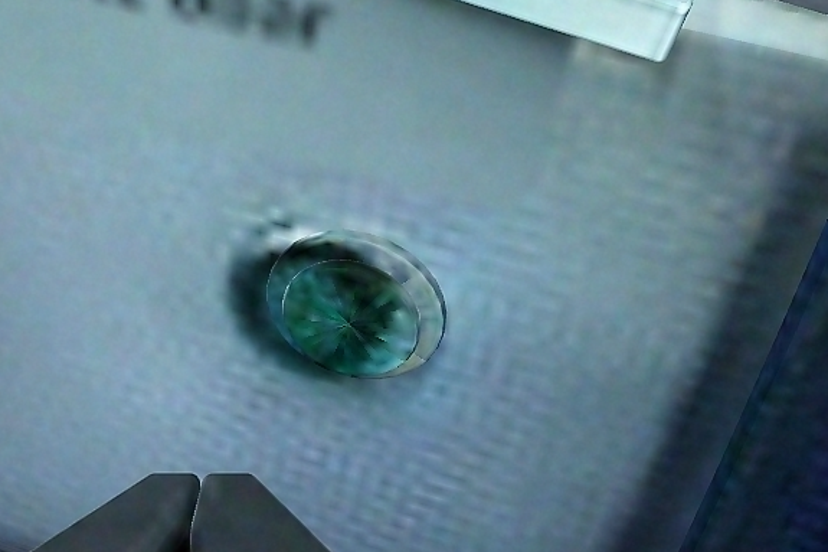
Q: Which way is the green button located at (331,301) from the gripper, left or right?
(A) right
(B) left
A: (A) right
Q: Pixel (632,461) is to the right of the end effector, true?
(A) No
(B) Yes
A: (B) Yes
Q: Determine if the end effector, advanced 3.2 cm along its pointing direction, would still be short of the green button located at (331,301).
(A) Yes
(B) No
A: (A) Yes
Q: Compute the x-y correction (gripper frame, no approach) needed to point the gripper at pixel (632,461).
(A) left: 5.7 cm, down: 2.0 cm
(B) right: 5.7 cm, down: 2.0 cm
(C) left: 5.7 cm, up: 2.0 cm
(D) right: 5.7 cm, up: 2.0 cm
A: (B) right: 5.7 cm, down: 2.0 cm
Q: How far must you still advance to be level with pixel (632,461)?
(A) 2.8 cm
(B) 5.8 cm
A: (B) 5.8 cm
